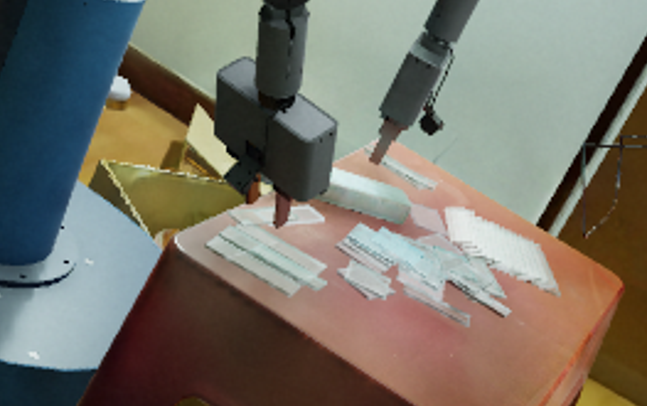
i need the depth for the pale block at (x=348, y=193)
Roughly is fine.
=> 1.5 metres.
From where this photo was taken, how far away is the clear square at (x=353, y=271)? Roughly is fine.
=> 1.4 metres.
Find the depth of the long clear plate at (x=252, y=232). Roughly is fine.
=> 1.4 metres.
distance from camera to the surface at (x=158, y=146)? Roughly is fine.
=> 2.8 metres.
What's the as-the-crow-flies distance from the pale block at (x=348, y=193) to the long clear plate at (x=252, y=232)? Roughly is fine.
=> 0.2 metres.
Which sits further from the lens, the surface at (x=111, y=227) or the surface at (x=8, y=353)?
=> The surface at (x=111, y=227).
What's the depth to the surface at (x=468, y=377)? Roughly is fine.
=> 1.3 metres.
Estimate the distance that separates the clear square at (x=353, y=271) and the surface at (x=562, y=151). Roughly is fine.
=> 1.4 metres.
